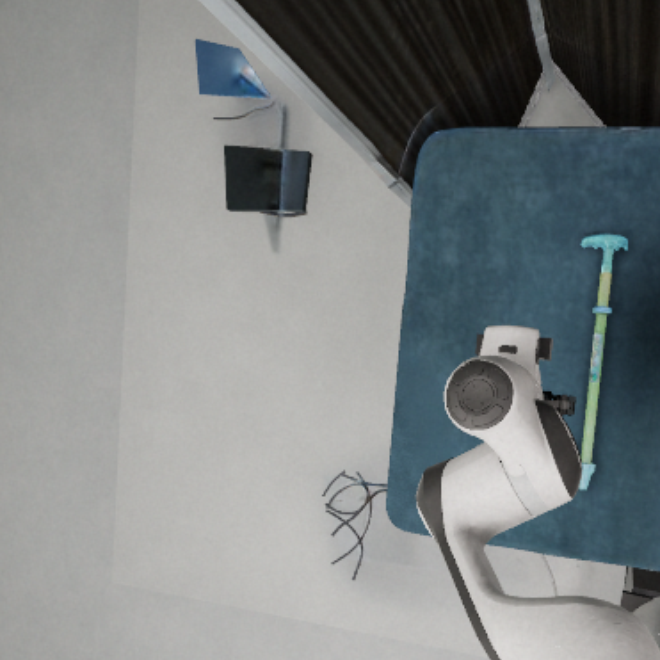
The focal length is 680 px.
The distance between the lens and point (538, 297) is 117 centimetres.
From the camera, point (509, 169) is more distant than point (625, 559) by 17 centimetres.
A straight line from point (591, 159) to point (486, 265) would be 24 centimetres long.
